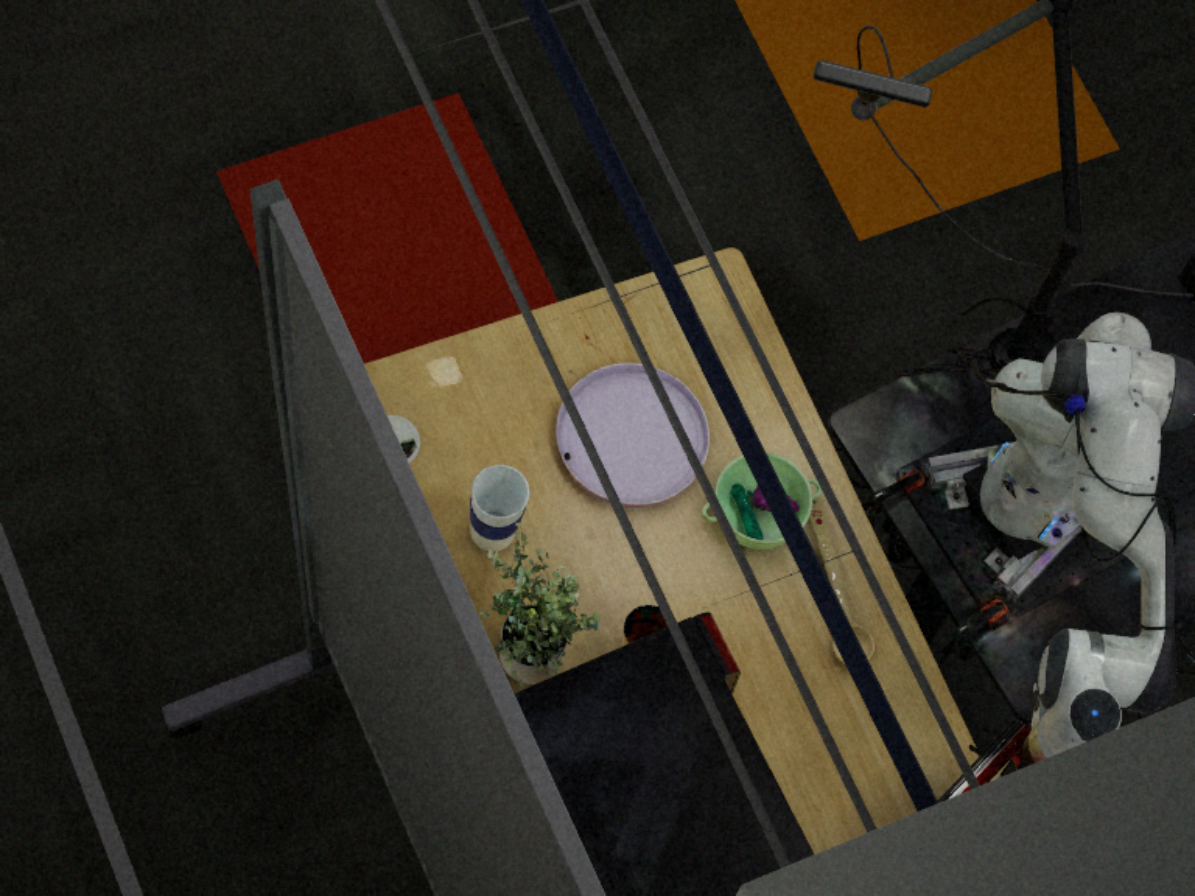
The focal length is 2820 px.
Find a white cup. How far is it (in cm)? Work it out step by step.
Location: (495, 495)
Opposite edges: (469, 508), (525, 508)
Span in pixels = 525 - 469 = 56 px
Real span ~ 8.8 cm
Depth = focal length * real span / span in pixels = 2820 * 8.8 / 56 = 443.1 cm
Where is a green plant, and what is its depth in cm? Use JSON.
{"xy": [526, 661], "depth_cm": 423.2}
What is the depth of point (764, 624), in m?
4.393
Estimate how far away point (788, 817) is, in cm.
396.4
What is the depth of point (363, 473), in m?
3.569
